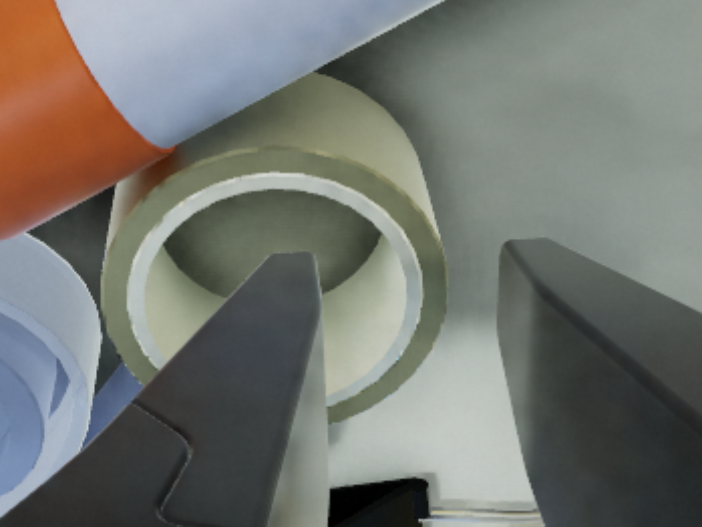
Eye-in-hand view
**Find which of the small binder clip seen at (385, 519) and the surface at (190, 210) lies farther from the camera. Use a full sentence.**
Of the small binder clip seen at (385, 519) and the surface at (190, 210), the one with the larger depth is the small binder clip seen at (385, 519).

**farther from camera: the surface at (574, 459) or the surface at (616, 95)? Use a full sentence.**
Of the surface at (574, 459) and the surface at (616, 95), the one farther from the camera is the surface at (616, 95).

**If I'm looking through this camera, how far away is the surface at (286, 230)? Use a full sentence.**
The z-distance from the camera to the surface at (286, 230) is 5.2 in.

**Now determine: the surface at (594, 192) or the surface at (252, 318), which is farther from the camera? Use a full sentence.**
Measured from the camera, the farther of the surface at (594, 192) and the surface at (252, 318) is the surface at (594, 192).

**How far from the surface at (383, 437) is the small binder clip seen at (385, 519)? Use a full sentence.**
The distance of the small binder clip seen at (385, 519) from the surface at (383, 437) is about 0.4 in.

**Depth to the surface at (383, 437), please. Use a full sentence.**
Along the camera's viewing axis, the surface at (383, 437) is 5.9 in out.

